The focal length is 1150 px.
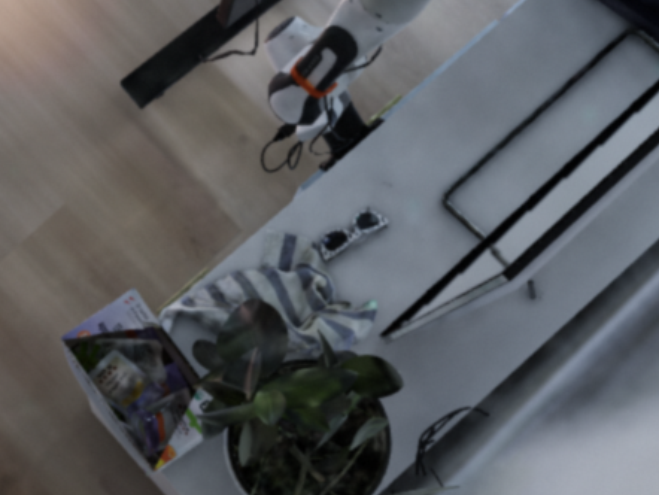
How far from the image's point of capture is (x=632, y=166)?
1.387 m

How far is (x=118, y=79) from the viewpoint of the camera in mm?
2570

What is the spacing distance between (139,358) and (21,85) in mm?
989

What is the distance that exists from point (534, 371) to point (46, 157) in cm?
112.8

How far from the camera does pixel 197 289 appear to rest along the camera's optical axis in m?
1.890

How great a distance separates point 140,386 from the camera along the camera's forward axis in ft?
5.819

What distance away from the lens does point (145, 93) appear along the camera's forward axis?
2496 mm

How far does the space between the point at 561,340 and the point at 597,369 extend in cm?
46.1

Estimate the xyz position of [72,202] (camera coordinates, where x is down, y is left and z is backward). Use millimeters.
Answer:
(-102, 559, -2488)

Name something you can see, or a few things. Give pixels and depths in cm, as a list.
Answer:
- potted plant (325, 409): 149.4 cm
- cardboard box (131, 313): 172.3 cm

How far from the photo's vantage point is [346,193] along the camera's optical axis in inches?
77.63

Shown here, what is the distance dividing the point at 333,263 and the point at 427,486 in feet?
1.404

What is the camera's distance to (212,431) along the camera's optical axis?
150.6 cm

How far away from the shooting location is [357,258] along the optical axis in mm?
1948

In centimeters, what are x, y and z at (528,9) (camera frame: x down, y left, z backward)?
(-40.3, -33.4, -210.3)
